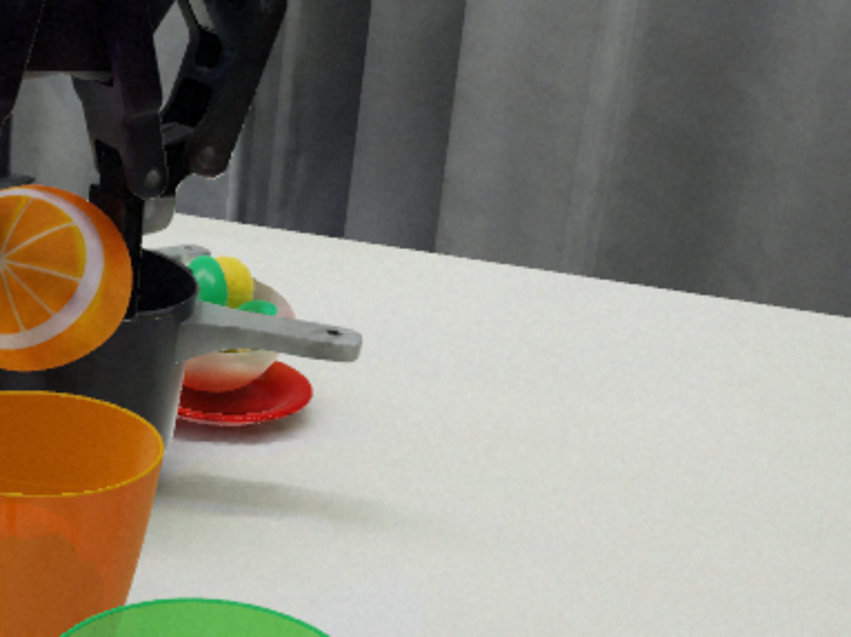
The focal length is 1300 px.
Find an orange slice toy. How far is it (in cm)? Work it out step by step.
Pixel: (67, 302)
Opposite edges: (15, 370), (71, 193)
Apparent size = √((71 - 15)² + (370 - 193)²) = 186 px
Physical size ≈ 5.4 cm
Distance from the camera = focal length × physical size / apparent size = 1300 × 5.4 / 186 = 37.7 cm
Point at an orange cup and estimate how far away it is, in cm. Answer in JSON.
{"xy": [54, 489], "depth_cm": 44.2}
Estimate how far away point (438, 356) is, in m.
0.761
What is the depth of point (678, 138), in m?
1.378
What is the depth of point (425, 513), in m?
0.570
